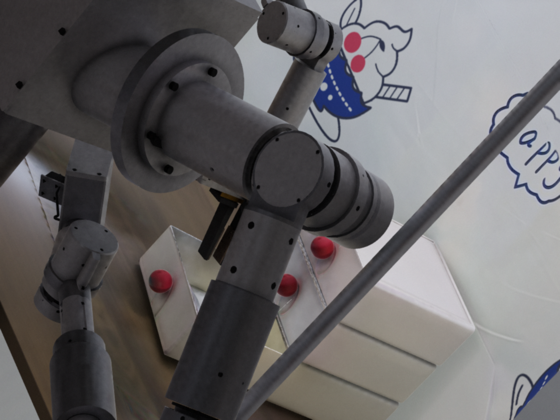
point (47, 191) vs point (120, 145), which is further away
Answer: point (47, 191)
whats closer to the camera point (281, 96) or point (64, 52)
Answer: point (64, 52)
Could you work out the distance between point (129, 210) and point (67, 352)? I need it in meters. Just the number.
Answer: 0.82
If I'm looking through this camera, how far away is point (67, 352)? I need it in meters. Just the number.
Answer: 1.98
Give me the range from the camera to point (129, 210). I need it in meters. Just the number.
Answer: 2.80
